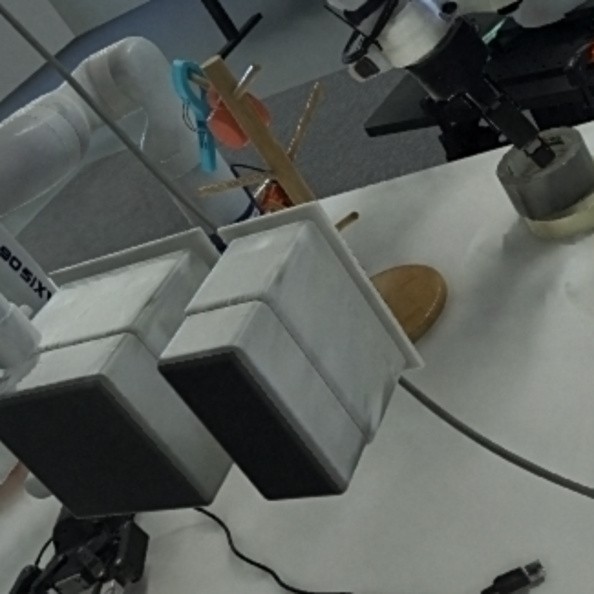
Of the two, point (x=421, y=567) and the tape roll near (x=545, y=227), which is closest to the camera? point (x=421, y=567)
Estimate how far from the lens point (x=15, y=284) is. 1010 millimetres
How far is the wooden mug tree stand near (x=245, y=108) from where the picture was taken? 957 millimetres
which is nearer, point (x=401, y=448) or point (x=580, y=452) point (x=580, y=452)
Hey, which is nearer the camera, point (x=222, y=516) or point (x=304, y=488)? point (x=304, y=488)
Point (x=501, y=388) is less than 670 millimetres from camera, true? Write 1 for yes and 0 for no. 0
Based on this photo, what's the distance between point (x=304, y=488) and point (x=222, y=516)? 536 millimetres
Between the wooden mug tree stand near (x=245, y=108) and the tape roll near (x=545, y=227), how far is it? 343 millimetres
